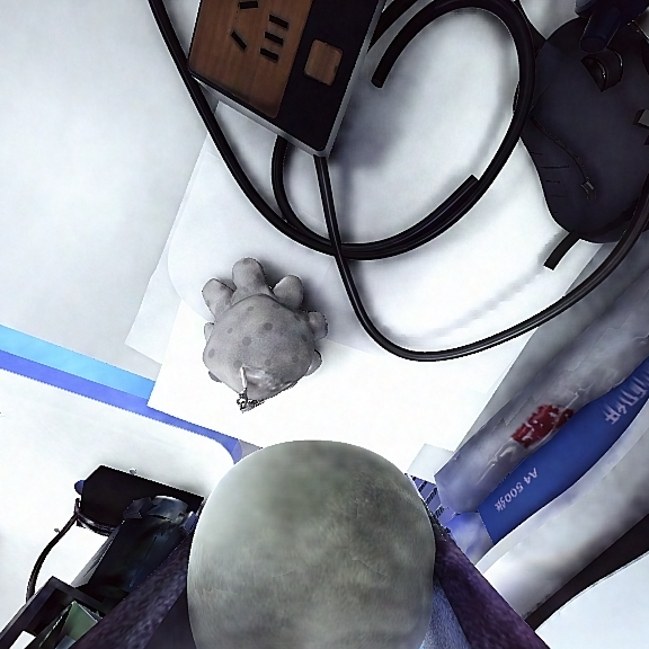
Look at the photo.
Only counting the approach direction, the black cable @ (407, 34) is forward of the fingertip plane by 4.6 inches.
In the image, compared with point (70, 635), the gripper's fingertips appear higher.
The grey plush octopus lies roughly 3.4 inches from the fingertips.
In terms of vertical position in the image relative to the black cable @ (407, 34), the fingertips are further down.
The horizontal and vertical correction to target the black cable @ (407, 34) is 1.5 inches right and 6.8 inches up.
